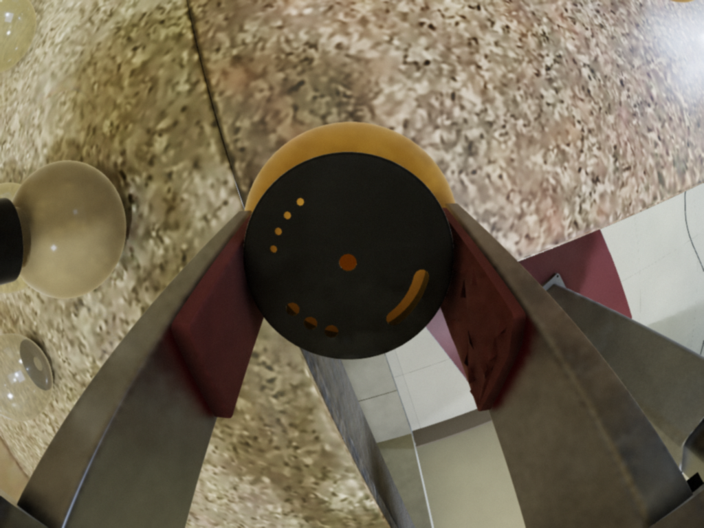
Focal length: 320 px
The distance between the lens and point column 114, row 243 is 14 centimeters.
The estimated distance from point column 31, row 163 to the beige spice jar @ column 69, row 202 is 15 centimeters.
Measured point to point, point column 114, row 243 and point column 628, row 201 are 33 centimeters apart.
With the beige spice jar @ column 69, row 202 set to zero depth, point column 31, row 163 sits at 5 centimeters.
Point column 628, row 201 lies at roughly 16 centimeters from the camera.
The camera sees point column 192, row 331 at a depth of 4 centimeters.
